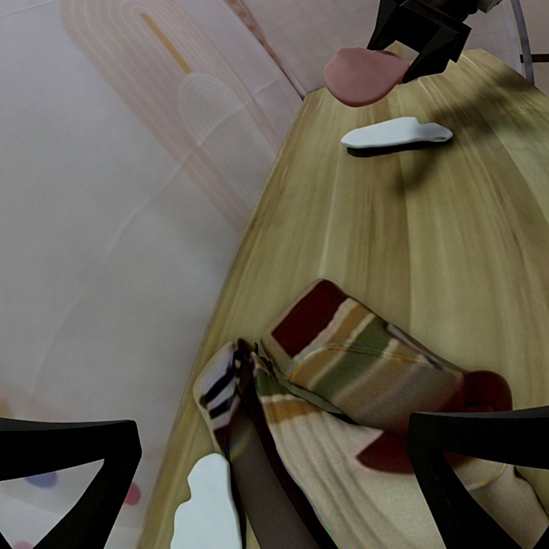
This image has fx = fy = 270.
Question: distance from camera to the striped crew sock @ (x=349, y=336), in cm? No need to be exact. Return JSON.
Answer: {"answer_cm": 20}

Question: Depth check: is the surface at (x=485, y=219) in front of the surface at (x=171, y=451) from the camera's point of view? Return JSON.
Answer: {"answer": true}

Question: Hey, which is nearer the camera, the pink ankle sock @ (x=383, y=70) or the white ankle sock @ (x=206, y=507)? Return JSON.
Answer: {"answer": "white ankle sock"}

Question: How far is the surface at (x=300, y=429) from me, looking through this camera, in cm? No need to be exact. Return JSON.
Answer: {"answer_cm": 15}

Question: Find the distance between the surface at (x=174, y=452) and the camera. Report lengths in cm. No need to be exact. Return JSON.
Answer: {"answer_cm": 23}

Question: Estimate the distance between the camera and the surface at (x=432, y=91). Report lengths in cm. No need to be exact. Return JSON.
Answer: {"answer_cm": 35}

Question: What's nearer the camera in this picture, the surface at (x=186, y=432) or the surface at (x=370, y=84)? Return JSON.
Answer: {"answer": "surface at (x=370, y=84)"}

